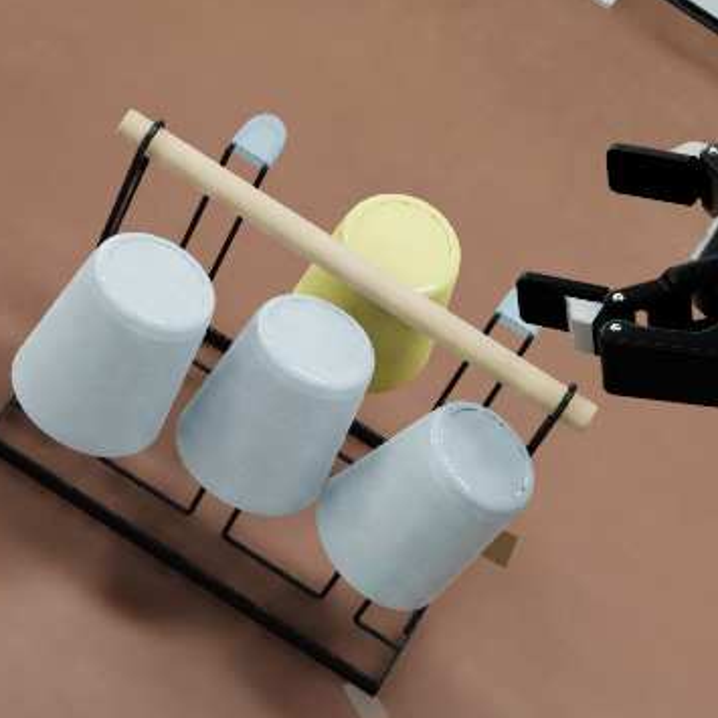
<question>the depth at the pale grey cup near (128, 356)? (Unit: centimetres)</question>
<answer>About 111.6 cm</answer>
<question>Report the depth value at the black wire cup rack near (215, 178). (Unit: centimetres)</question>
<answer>About 115.2 cm</answer>
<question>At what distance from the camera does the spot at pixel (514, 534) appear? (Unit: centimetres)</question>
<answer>About 132.8 cm</answer>
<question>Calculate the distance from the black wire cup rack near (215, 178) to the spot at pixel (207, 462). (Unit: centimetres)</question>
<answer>About 12.7 cm</answer>
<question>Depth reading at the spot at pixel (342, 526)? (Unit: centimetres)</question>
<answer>About 115.8 cm</answer>
